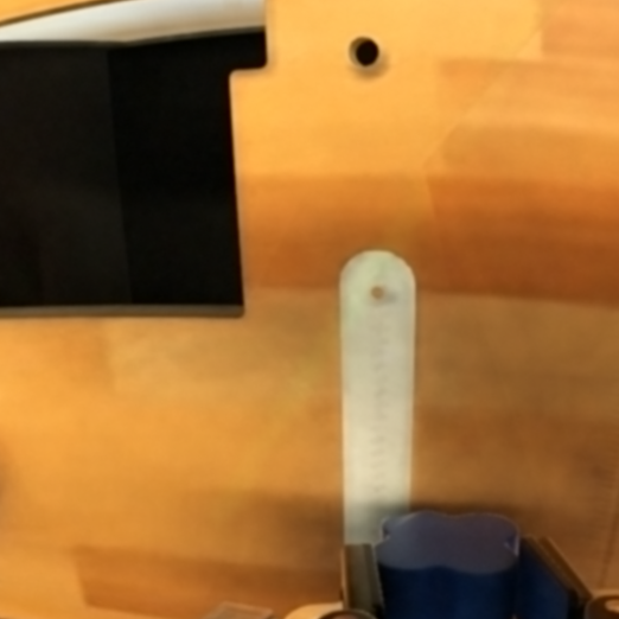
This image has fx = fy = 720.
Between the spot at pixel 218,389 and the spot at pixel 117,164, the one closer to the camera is the spot at pixel 218,389.
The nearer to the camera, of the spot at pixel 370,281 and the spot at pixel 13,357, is the spot at pixel 370,281.
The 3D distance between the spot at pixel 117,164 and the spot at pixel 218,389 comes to 0.423 metres.
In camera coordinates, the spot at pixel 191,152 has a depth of 0.561 metres.
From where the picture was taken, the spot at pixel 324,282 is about 0.186 metres away.
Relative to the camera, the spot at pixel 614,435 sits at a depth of 0.180 metres.
